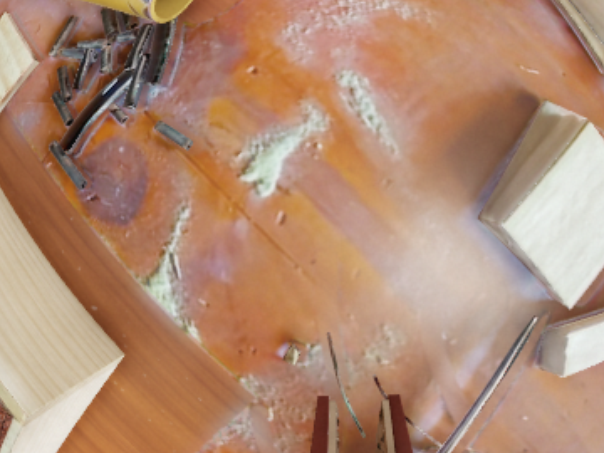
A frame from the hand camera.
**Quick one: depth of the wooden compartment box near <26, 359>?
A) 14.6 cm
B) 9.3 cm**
B

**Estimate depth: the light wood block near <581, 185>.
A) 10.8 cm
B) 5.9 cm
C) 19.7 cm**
A

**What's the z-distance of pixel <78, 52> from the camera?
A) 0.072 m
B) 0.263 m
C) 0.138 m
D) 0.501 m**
C

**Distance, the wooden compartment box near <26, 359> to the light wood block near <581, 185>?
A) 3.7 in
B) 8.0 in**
B

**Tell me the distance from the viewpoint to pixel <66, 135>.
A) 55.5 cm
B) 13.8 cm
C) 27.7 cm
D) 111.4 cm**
B

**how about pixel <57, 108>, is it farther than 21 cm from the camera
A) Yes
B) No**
B

